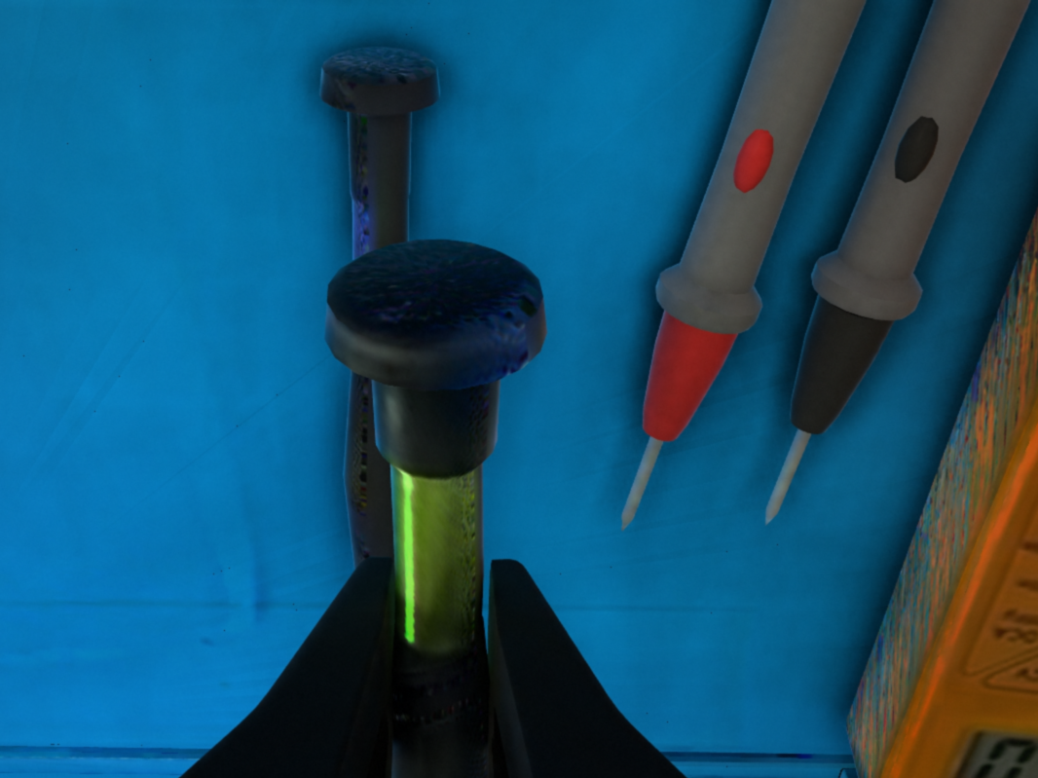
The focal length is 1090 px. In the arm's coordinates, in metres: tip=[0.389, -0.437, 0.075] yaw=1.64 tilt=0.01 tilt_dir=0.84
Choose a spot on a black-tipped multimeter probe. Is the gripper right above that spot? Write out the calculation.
Black-tipped multimeter probe: pixel (975, 54)
Going straight down, the gripper lands at: (442, 367)
Offset right in the image: about 0.060 m
Offset up in the image: about 0.049 m
Image right, in the arm's axes = (cos(yaw), sin(yaw)) = (cos(1.64), sin(1.64)) = (-0.069, 0.998)
Image up, in the arm's axes = (-sin(yaw), cos(yaw)) = (-0.998, -0.069)
Move = offset right * image right + offset up * image up = 0.060 * (-0.069, 0.998) + 0.049 * (-0.998, -0.069) = (-0.053, 0.056) m
New position = tip + move = (0.389, -0.437) + (-0.053, 0.056) = (0.336, -0.381) m
Distance to move = sqrt((-0.053)^2 + 0.056^2) = 0.077 m
Lined up (within 0.02 m)? 0.077 >= 0.02, so no
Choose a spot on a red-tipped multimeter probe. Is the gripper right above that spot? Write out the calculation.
Red-tipped multimeter probe: pixel (795, 83)
Going straight down, the gripper lands at: (442, 367)
Offset right in the image: about 0.040 m
Offset up in the image: about 0.045 m
Image right, in the arm's axes = (cos(yaw), sin(yaw)) = (cos(1.64), sin(1.64)) = (-0.069, 0.998)
Image up, in the arm's axes = (-sin(yaw), cos(yaw)) = (-0.998, -0.069)
Move = offset right * image right + offset up * image up = 0.040 * (-0.069, 0.998) + 0.045 * (-0.998, -0.069) = (-0.048, 0.037) m
New position = tip + move = (0.389, -0.437) + (-0.048, 0.037) = (0.341, -0.400) m
Distance to move = sqrt((-0.048)^2 + 0.037^2) = 0.061 m
Lined up (within 0.02 m)? 0.061 >= 0.02, so no
